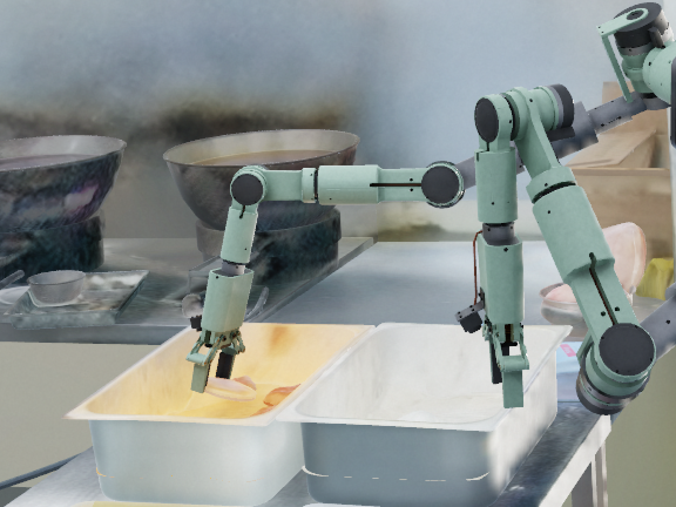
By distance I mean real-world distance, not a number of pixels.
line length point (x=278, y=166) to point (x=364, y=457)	1.38 metres
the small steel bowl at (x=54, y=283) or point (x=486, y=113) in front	point (x=486, y=113)
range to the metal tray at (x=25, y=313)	3.98 metres
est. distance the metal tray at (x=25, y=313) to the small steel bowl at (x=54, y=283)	0.19 metres
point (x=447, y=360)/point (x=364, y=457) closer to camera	point (x=364, y=457)
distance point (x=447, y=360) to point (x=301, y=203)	0.97 metres
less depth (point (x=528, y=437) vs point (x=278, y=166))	point (x=528, y=437)
